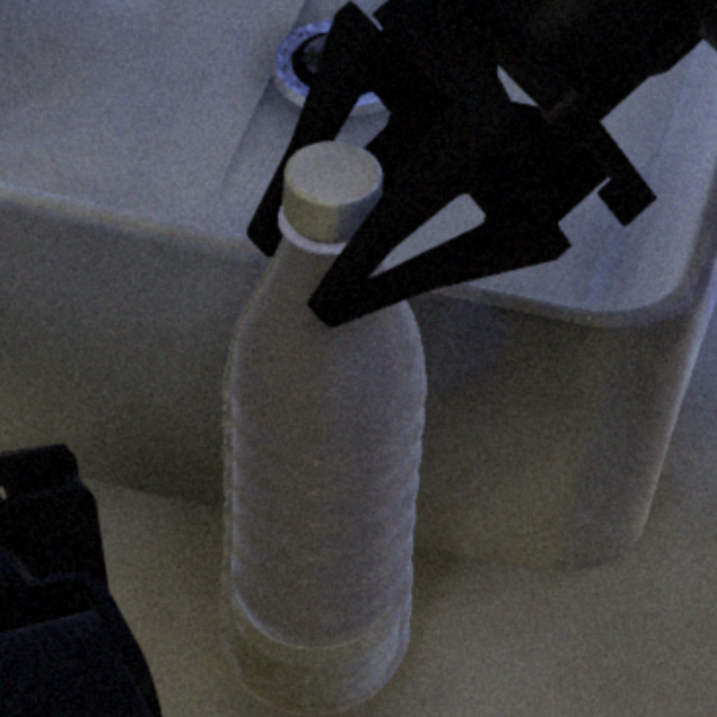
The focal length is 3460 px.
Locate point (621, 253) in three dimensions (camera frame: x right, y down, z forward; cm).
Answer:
(10.2, -4.1, 134.1)

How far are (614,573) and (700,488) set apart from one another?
0.187 feet

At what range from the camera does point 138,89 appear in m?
1.39

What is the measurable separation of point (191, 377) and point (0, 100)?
0.541 feet

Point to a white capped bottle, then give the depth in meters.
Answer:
(343, 194), 1.047 meters

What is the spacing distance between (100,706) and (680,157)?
503 millimetres

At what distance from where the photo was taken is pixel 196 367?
1236 mm

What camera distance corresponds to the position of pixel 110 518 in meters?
1.28

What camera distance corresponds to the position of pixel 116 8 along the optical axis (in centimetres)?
138.0

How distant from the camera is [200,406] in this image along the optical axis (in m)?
1.25

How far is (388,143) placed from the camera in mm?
1103

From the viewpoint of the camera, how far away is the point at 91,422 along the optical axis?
127.2 centimetres

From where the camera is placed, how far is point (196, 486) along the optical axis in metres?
1.28

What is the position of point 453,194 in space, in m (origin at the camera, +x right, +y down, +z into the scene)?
(0.028, -0.049, 1.035)
